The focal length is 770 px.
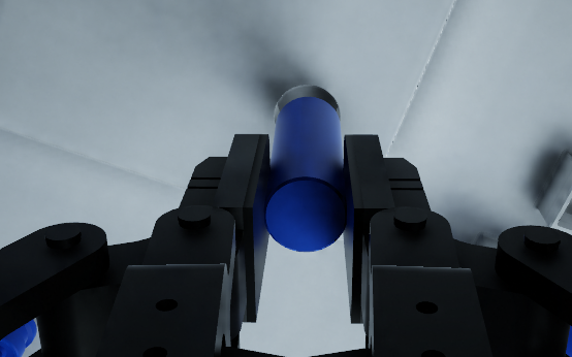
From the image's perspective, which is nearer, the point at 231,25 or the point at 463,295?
the point at 463,295

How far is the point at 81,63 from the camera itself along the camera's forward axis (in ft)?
0.64

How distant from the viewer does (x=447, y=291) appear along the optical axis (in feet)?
0.29

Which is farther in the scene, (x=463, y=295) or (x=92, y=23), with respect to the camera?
(x=92, y=23)

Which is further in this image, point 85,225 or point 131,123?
point 131,123

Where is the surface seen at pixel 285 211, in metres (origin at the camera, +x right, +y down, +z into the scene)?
(0.000, 0.006, 0.145)

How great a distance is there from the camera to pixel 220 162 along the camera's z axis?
151 mm

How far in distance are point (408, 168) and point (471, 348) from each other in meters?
0.07

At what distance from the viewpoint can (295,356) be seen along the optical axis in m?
0.24

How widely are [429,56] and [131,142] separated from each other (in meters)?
0.08

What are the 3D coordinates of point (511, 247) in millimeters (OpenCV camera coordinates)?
(32, 10, 108)

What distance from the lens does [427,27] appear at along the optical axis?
0.19 m

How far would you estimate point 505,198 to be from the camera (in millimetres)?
220

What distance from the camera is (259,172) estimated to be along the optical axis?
136 mm

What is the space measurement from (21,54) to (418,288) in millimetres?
140

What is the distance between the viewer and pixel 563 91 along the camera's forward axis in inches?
8.11

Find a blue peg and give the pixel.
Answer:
(297, 207)
